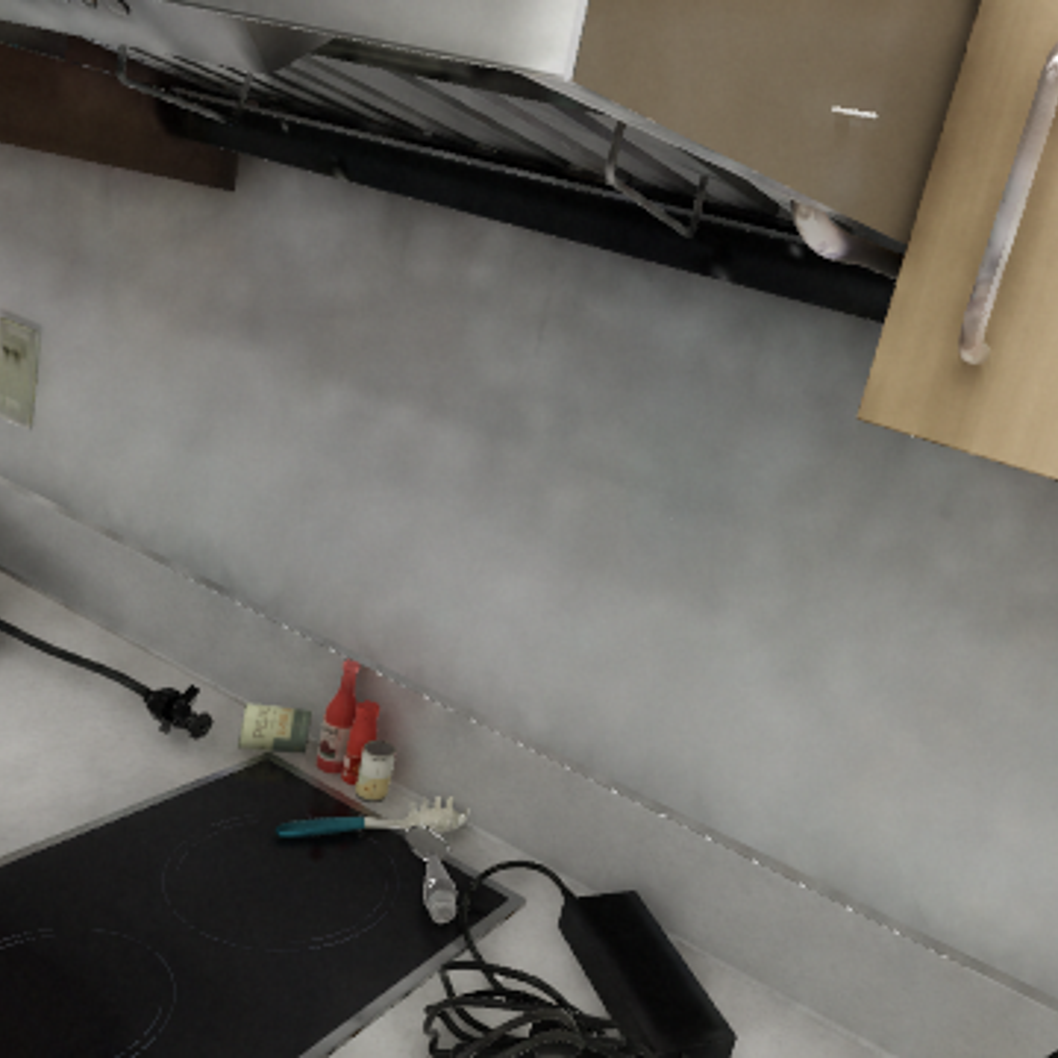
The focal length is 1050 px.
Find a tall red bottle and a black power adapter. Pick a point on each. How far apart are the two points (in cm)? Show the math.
Tall red bottle: pixel (342, 712), depth ≈ 97.0 cm
Black power adapter: pixel (630, 977), depth ≈ 77.7 cm
Gap across the image ≈ 31.9 cm
Depth gap = 97.0 - 77.7 = 19.3 cm
Total distance = √(gap across the image² + depth gap²) = √(31.9² + 19.3²) = 37.3 cm
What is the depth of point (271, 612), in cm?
105.6
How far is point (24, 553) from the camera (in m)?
1.203
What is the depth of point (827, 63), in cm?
27.8
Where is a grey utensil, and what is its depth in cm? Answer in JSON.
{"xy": [433, 853], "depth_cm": 88.3}
